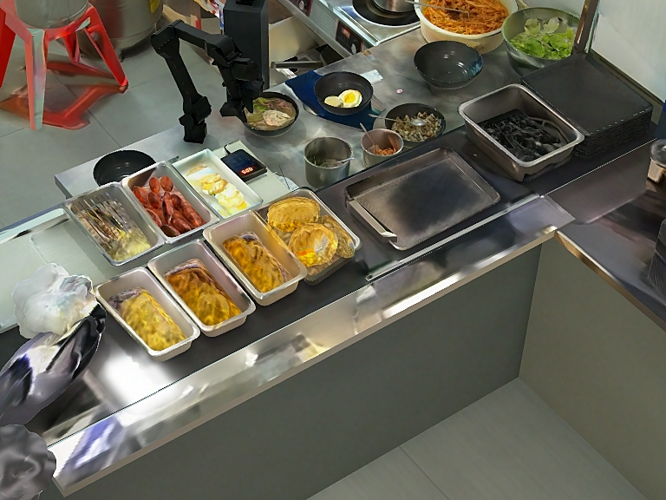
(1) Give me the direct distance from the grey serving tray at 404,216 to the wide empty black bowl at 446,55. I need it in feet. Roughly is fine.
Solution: About 3 ft
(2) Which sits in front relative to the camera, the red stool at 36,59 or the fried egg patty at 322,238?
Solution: The fried egg patty
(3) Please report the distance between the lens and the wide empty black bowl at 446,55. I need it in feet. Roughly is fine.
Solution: About 15 ft
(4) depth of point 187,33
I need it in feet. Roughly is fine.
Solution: About 13 ft
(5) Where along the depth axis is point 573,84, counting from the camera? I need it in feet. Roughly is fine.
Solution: About 14 ft
